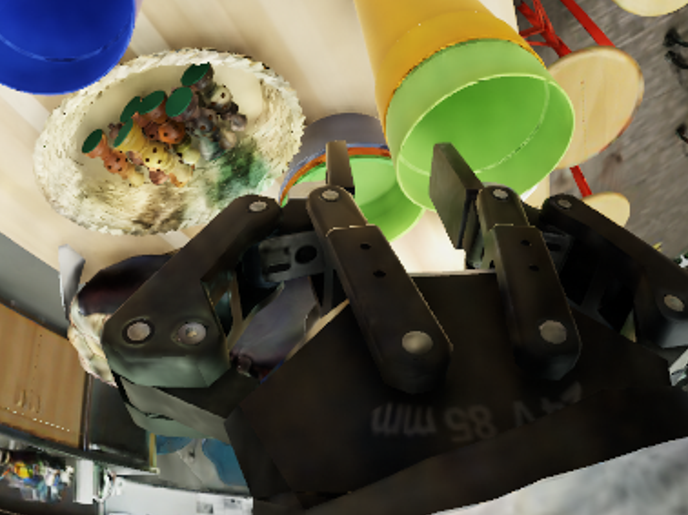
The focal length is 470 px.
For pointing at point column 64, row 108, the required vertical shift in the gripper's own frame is down.
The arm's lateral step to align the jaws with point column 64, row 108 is 20.8 cm left.
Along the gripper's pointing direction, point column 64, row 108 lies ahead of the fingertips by 15.1 cm.
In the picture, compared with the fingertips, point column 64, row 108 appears higher.
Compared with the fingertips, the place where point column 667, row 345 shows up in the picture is lower.
